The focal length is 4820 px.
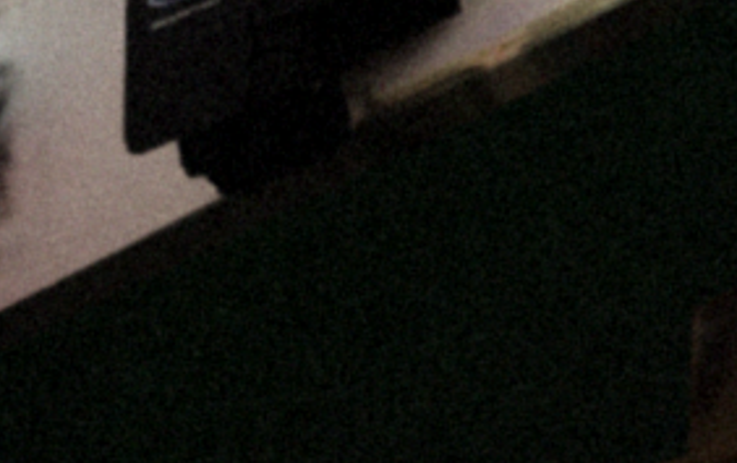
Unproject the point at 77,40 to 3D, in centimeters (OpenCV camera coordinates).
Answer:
(-16.7, -10.9, 275.4)

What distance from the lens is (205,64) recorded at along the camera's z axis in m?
2.56

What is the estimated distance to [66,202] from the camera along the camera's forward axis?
2.65 metres

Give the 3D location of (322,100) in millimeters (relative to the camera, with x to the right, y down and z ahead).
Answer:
(-24, -70, 2564)

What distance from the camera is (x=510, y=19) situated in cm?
257.3

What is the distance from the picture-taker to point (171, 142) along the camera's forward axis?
2.64m

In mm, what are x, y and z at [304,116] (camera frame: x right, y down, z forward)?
(-34, -61, 2551)

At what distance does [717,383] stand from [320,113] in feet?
0.92

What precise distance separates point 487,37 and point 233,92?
14.5cm

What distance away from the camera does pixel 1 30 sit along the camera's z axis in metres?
2.80

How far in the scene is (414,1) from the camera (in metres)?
2.59

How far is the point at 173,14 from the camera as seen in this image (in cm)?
260.2

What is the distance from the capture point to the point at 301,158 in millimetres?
2562

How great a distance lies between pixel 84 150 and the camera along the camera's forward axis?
2.68 m
